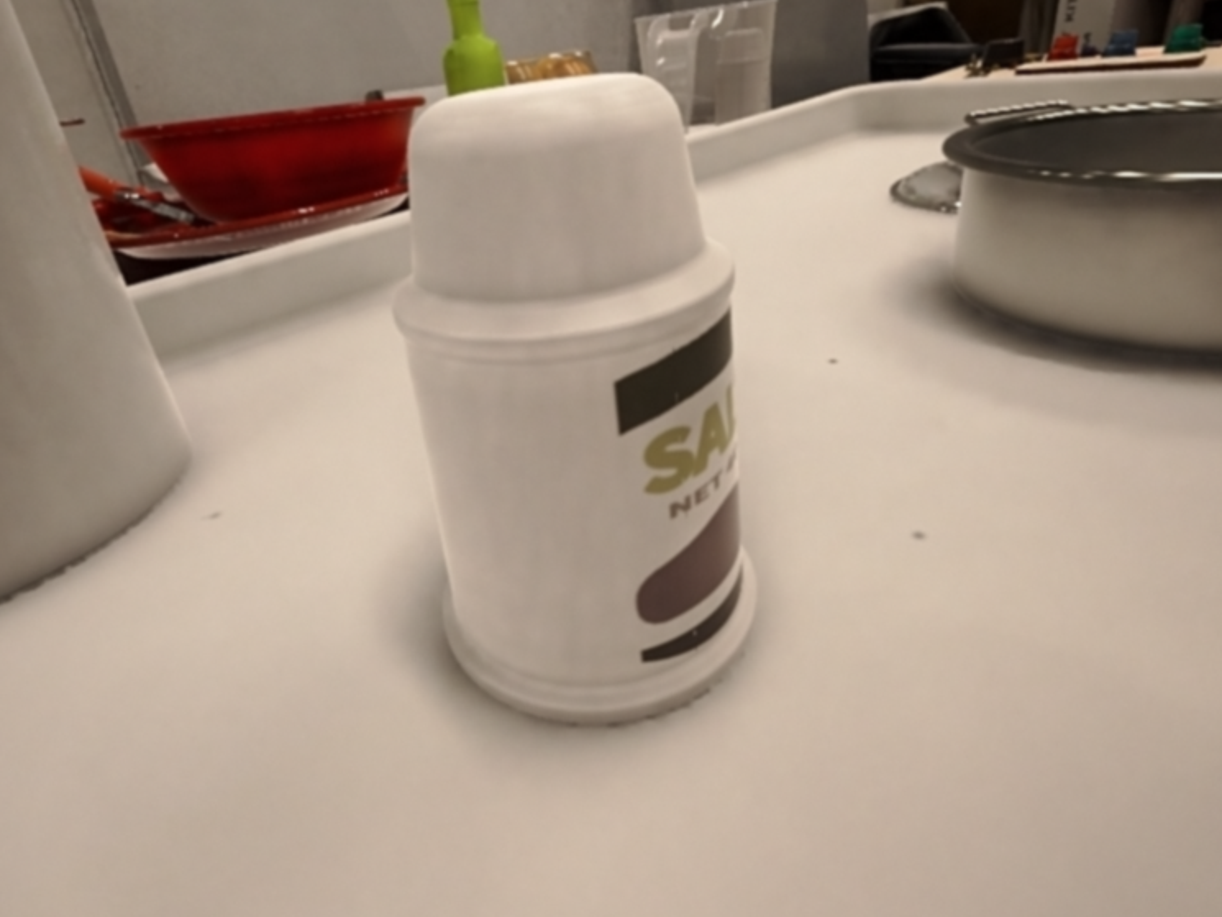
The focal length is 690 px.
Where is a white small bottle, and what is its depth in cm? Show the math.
Position in the image: (579, 561)
Edges: (537, 82), (617, 721)
Size in pixels = √((617 − 537)² + (721 − 82)²) = 644 px
Real size ≈ 7.1 cm
Distance from the camera = focal length × real size ÷ size in pixels = 690 × 7.1 ÷ 644 = 7.6 cm
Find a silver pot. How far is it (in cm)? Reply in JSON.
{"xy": [1216, 256], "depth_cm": 13.1}
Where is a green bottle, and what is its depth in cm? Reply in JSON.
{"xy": [460, 59], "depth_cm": 45.9}
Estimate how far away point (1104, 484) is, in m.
0.111
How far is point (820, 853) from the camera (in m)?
0.068
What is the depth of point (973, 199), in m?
0.170
